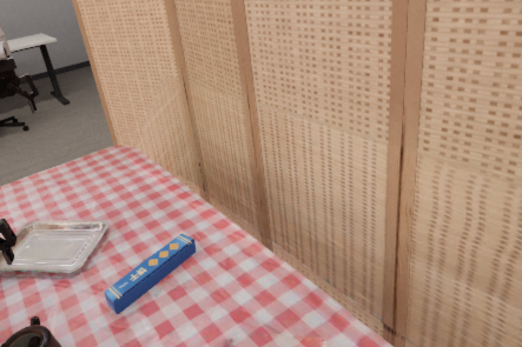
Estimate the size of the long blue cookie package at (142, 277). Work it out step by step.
True size ≈ 22.2 cm
Edge pixels: (106, 306), (193, 238)
Size in the image = sqrt((193 - 106)^2 + (306 - 238)^2) = 110 px
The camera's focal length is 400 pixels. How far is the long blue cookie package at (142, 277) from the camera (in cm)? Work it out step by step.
Distance from the camera = focal length * true size / size in the image = 400 * 22.2 / 110 = 80.7 cm
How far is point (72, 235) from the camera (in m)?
1.034
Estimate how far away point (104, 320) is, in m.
0.775
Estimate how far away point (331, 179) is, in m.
1.062
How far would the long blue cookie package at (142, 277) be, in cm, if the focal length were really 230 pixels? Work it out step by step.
Distance from the camera = focal length * true size / size in the image = 230 * 22.2 / 110 = 46.4 cm
